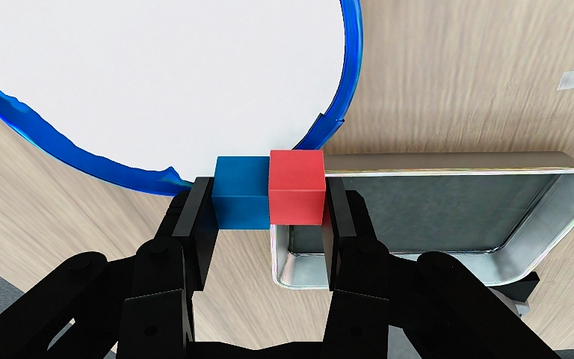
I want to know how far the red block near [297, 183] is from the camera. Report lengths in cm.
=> 13.2 cm.
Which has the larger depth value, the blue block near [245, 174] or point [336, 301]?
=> The blue block near [245, 174].
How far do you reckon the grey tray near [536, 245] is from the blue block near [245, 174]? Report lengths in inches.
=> 9.3 in.
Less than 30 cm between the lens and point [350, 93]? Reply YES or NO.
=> YES.
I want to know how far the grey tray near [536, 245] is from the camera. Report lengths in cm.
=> 27.0 cm.
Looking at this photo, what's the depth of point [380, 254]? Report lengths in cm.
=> 10.1 cm.
